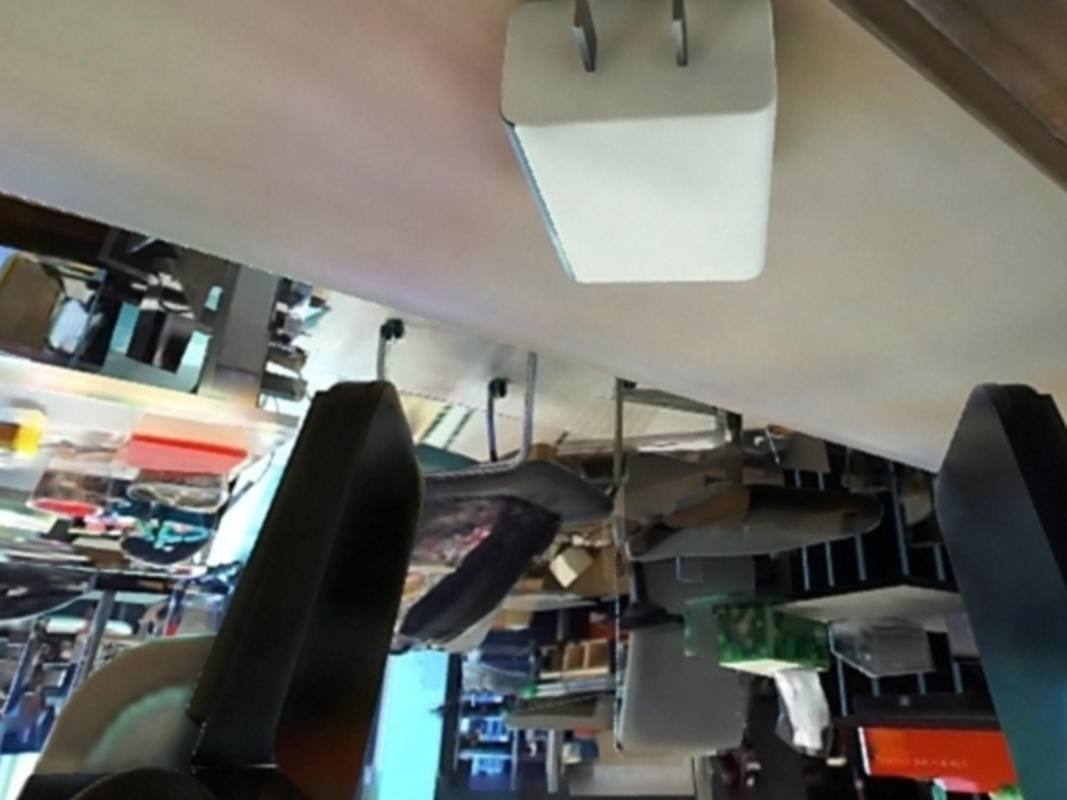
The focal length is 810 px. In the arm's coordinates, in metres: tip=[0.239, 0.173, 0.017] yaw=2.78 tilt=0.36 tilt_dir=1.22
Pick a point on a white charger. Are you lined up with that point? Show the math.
White charger: at (677, 121)
Spot straight below the gripper: (669, 144)
Error right in the image ≈ 0.000 m
Error up in the image ≈ 0.005 m
Image right, in the arm's axes = (cos(yaw), sin(yaw)) = (cos(2.78), sin(2.78)) = (-0.935, 0.354)
Image up, in the arm's axes = (-sin(yaw), cos(yaw)) = (-0.354, -0.935)
Move = error right * image right + error up * image up = 0.000 * (-0.935, 0.354) + 0.005 * (-0.354, -0.935) = (-0.002, -0.005) m
New position = tip + move = (0.239, 0.173) + (-0.002, -0.005) = (0.237, 0.168) m
Distance to move = sqrt((-0.002)^2 + (-0.005)^2) = 0.005 m
Lined up (within 0.02 m)? 0.005 < 0.02, so yes
